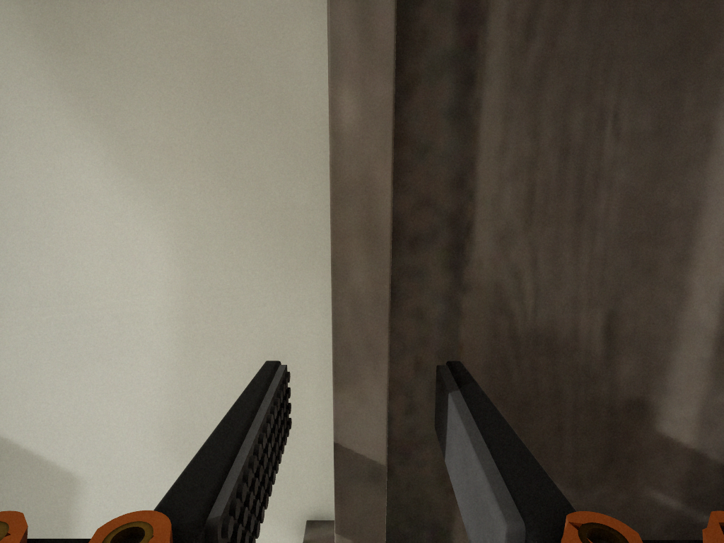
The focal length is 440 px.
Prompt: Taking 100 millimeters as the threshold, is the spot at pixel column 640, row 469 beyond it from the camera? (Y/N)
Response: Y

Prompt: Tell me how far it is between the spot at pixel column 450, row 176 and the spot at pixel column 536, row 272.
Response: about 48 millimeters

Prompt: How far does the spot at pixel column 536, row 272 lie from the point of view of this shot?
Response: about 161 millimeters

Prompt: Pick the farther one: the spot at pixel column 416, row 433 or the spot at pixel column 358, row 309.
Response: the spot at pixel column 416, row 433

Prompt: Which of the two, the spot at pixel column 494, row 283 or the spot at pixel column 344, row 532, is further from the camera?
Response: the spot at pixel column 494, row 283

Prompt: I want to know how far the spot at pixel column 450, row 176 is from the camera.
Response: about 152 millimeters

